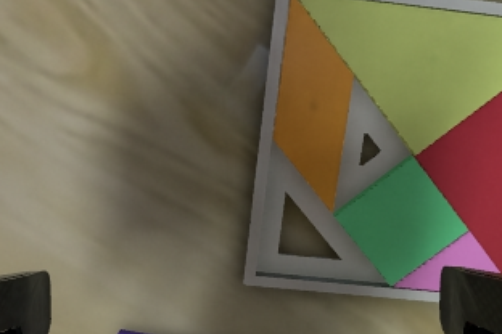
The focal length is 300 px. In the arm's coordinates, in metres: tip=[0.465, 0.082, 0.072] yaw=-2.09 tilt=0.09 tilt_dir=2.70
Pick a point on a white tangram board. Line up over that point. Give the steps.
White tangram board: pixel (362, 118)
Where the gripper would land: (254, 203)
Gap right in the picture ≈ 0.045 m
Gap up in the picture ≈ 0.035 m
Picture right, in the arm's axes = (cos(yaw), sin(yaw)) = (cos(-2.09), sin(-2.09)) = (-0.496, -0.868)
Picture up, in the arm's axes = (-sin(yaw), cos(yaw)) = (0.868, -0.496)
Move = gap right * picture right + gap up * picture up = 0.045 * (-0.496, -0.868) + 0.035 * (0.868, -0.496) = (0.008, -0.056) m
Goal = tip + move = (0.465, 0.082) + (0.008, -0.056) = (0.473, 0.026) m
Distance to move = sqrt(0.008^2 + (-0.056)^2) = 0.057 m
Lined up to begin with (within 0.02 m)? 0.057 >= 0.02, so no
